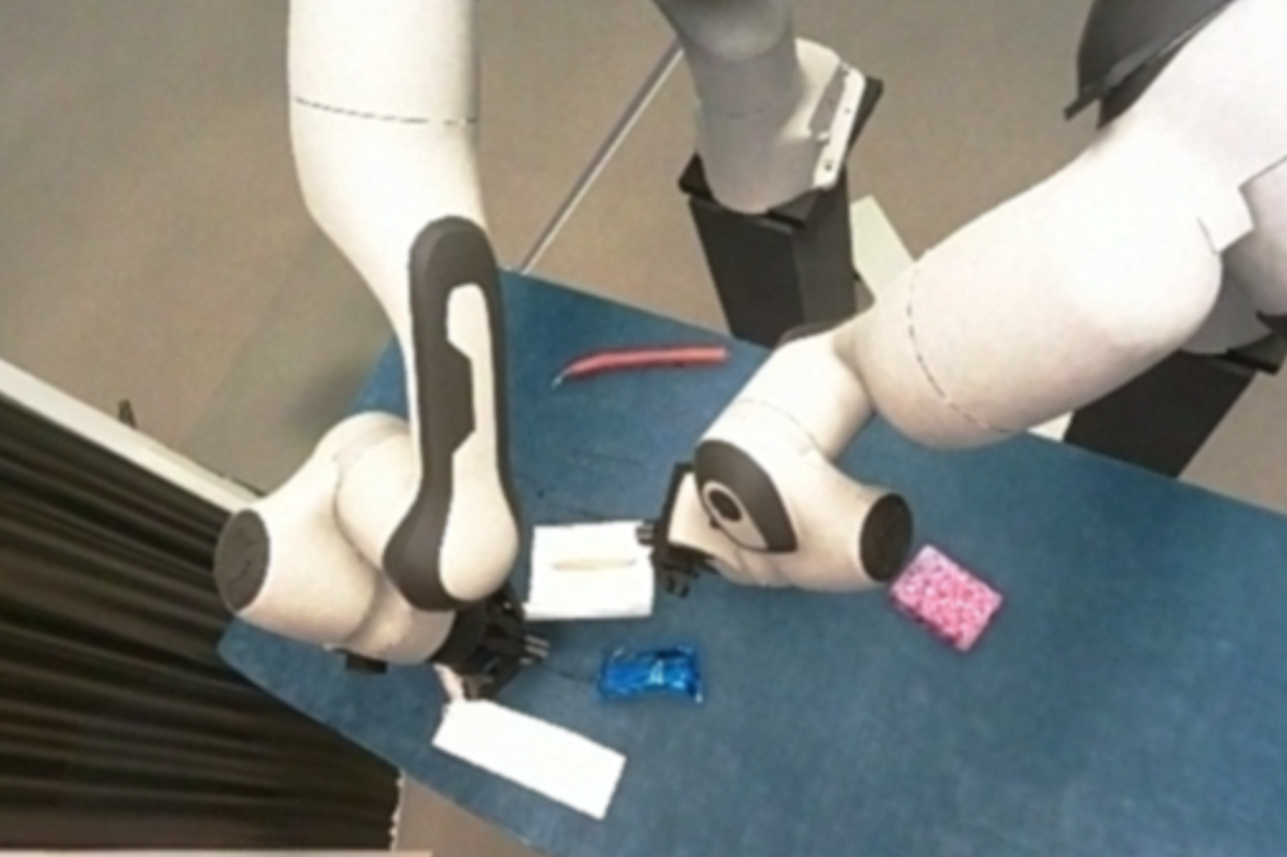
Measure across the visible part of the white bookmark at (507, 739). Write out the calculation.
Physical size ≈ 21.1 cm
Edge pixels: (442, 707), (612, 791)
Size in the image = √((612 - 442)² + (791 - 707)²) = 190 px
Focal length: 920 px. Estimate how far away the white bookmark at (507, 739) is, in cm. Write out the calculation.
Distance = focal length · physical size / size in the image = 920 · 21.1 / 190 = 102.2 cm
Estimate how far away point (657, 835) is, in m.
0.91
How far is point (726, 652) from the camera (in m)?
0.95
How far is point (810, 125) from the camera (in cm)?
100.2
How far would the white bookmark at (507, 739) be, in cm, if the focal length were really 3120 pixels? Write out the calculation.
Distance = focal length · physical size / size in the image = 3120 · 21.1 / 190 = 346.5 cm
